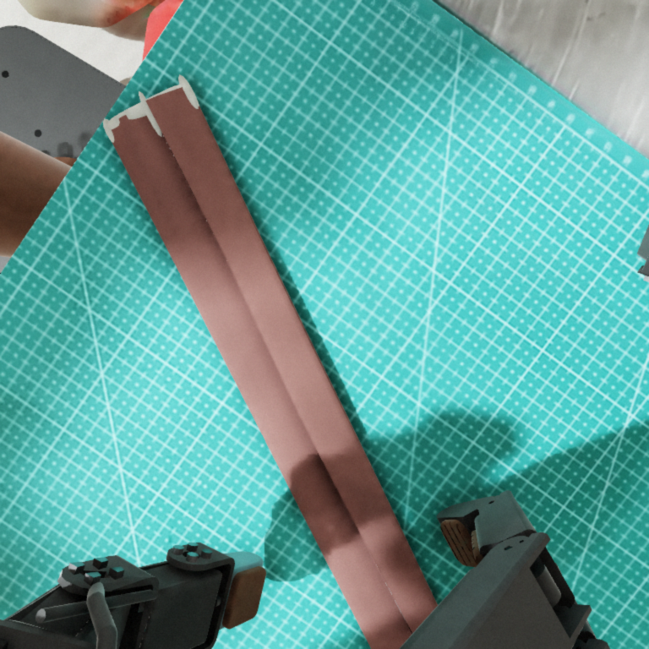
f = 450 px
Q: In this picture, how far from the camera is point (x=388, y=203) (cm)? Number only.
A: 18.7
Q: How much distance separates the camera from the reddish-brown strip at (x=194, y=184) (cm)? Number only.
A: 17.9
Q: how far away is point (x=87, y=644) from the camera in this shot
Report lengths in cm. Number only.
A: 10.1
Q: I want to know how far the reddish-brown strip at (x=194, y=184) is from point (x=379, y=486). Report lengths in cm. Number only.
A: 14.6
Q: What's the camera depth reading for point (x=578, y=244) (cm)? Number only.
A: 18.8
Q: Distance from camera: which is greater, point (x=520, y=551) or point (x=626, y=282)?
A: point (x=626, y=282)
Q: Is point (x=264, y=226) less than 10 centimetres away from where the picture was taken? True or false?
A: False
